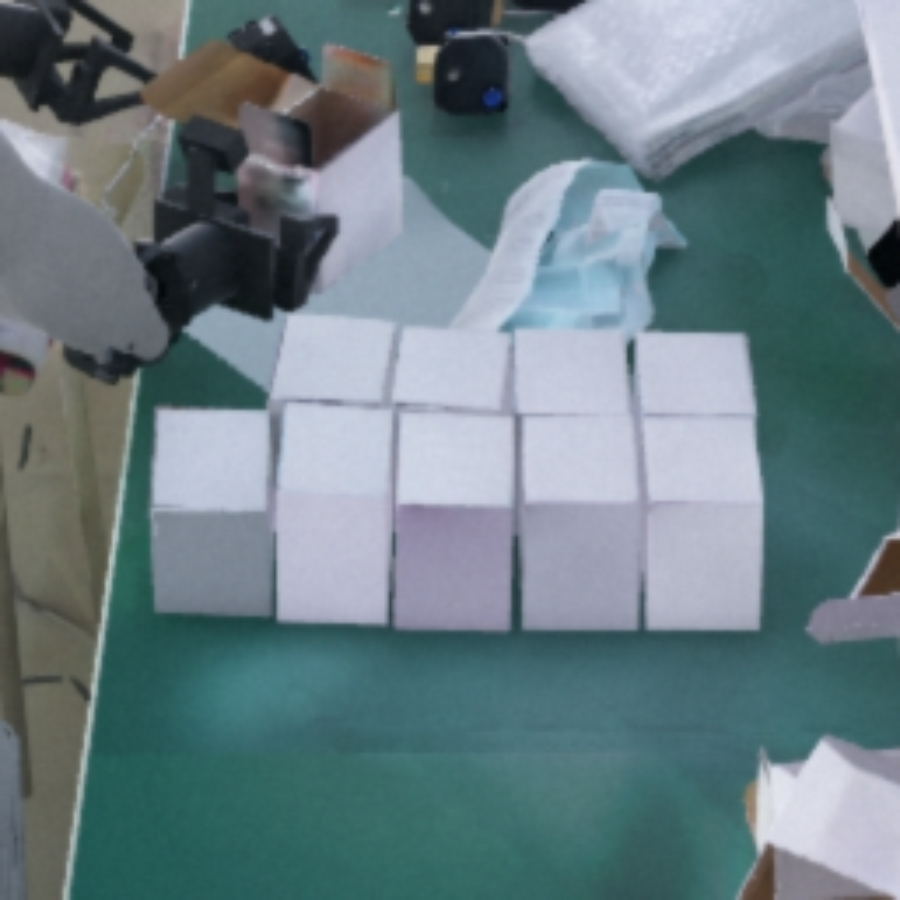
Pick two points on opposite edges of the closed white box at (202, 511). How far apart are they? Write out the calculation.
Real size ≈ 7.9 cm
Opposite edges: (150, 511), (272, 511)
Size in the image = 272 − 150 = 122 px
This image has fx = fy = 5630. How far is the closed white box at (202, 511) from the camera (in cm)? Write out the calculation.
Distance = focal length × real size ÷ size in the image = 5630 × 7.9 ÷ 122 = 364.6 cm
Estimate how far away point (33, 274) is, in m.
3.745
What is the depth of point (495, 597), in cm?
366.3
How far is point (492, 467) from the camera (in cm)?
367.1
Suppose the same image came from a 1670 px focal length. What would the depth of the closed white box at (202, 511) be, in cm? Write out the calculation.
Distance = focal length × real size ÷ size in the image = 1670 × 7.9 ÷ 122 = 108.1 cm
